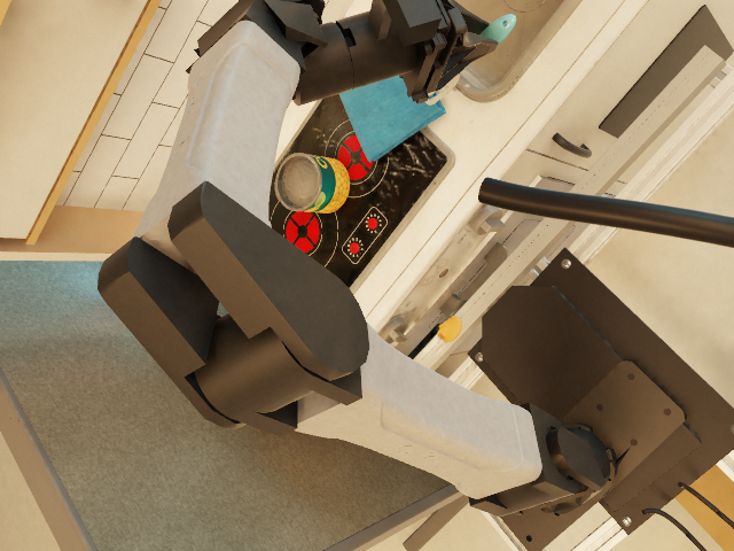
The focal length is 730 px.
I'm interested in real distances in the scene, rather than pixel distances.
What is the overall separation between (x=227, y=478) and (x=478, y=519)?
608mm

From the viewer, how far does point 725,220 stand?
0.282 m

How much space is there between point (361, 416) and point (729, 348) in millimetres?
876

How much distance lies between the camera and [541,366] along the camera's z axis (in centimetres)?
67.2

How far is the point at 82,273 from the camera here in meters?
1.039

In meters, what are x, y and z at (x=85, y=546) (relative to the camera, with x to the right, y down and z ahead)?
(-0.282, 0.271, 0.726)

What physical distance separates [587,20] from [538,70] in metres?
0.063

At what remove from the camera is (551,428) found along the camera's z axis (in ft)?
1.859

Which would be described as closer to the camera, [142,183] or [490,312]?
[490,312]

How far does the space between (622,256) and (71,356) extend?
2.775 ft

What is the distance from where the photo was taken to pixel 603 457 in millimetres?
621

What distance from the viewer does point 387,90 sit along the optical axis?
80.0cm

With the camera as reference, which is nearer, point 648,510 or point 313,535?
point 648,510

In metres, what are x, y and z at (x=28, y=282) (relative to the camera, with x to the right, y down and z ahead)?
(-0.448, 0.010, 0.960)

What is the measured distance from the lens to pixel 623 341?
63.6cm

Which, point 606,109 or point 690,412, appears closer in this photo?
point 690,412

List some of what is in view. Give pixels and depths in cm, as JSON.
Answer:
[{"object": "spatula", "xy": [493, 32], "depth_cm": 67.4}]

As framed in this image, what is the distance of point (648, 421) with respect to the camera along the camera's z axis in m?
0.619
